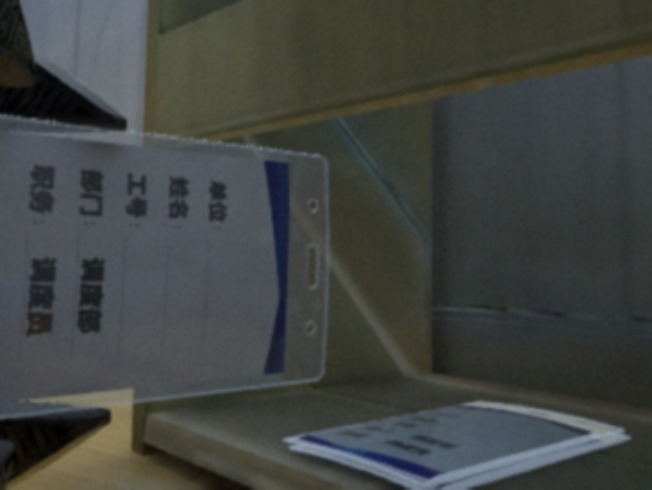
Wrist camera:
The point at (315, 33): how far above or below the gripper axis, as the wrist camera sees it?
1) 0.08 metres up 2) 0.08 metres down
1) 0.08 metres up
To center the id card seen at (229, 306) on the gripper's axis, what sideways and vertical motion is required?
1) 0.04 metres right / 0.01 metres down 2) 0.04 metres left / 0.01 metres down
1) 0.04 metres right / 0.01 metres down
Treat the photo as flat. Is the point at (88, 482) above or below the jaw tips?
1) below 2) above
1) below
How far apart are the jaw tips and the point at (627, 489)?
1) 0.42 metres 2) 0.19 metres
2) 0.19 metres
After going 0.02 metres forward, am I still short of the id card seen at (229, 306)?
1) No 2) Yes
2) Yes
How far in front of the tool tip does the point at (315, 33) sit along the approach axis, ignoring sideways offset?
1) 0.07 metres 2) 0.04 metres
1) 0.07 metres
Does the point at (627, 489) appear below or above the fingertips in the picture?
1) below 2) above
1) below
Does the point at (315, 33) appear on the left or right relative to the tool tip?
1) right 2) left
1) right
